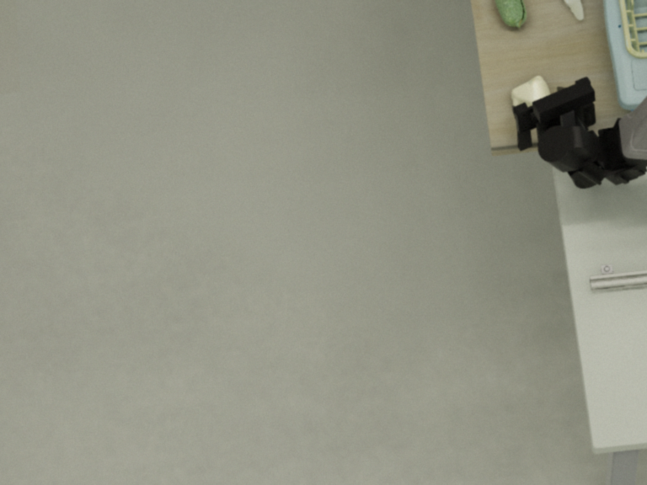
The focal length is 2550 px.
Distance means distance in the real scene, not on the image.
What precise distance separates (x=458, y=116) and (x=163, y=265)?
2.052 feet

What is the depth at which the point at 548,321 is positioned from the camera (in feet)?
15.243

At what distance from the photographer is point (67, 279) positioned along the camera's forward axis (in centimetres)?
474.9

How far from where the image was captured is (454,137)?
4.810 m

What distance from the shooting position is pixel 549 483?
177.97 inches

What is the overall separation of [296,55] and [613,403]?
4.436 feet

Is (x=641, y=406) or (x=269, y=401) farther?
(x=269, y=401)

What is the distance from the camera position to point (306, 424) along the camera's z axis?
4599 millimetres

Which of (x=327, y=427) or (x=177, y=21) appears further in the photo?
(x=177, y=21)

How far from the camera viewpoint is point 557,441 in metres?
4.551

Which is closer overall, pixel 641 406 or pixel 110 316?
pixel 641 406

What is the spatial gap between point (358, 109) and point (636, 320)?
45.05 inches

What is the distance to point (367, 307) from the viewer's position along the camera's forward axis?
15.362 ft

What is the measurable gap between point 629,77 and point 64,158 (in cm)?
135.6

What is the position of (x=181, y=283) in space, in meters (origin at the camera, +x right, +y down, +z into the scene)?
(-0.263, 0.076, 4.729)

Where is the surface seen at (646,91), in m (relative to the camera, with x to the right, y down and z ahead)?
(0.491, -0.230, 3.888)

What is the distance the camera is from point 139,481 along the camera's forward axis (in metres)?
4.578
